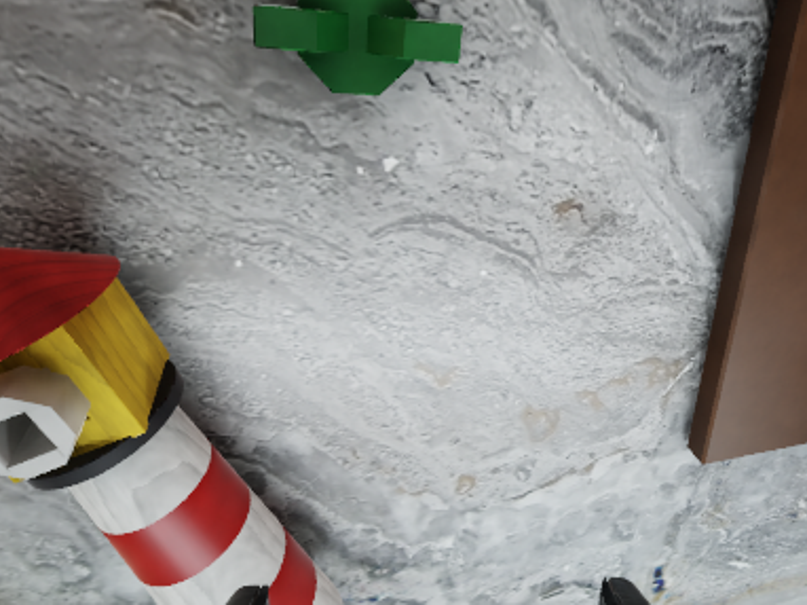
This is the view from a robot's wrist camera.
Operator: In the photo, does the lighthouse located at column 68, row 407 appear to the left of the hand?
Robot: yes
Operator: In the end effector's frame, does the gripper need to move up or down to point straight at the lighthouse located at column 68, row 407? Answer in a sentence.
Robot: To aim directly at the lighthouse located at column 68, row 407, the end effector must shift, in its own frame, up.
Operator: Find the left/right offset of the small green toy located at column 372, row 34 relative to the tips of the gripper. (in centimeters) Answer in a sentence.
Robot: The side-to-side move that centers the gripper on the small green toy located at column 372, row 34 is 1.2 centimeters left.
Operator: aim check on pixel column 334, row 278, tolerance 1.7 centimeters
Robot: no
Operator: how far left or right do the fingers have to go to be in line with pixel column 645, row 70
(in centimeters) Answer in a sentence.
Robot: For the fingers to line up with pixel column 645, row 70, the hand should shift 5.4 centimeters right.
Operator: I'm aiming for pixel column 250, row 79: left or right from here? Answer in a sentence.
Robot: In the photo, pixel column 250, row 79 is found to the left of the gripper.
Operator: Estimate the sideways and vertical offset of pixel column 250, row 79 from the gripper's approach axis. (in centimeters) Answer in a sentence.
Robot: The alignment correction needed for pixel column 250, row 79 in the gripper's frame is 4.2 centimeters left and 7.3 centimeters up.
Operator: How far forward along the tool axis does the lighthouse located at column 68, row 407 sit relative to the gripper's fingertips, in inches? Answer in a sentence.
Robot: The along-axis distance from the fingertips to the lighthouse located at column 68, row 407 works out to 1.0 inches.
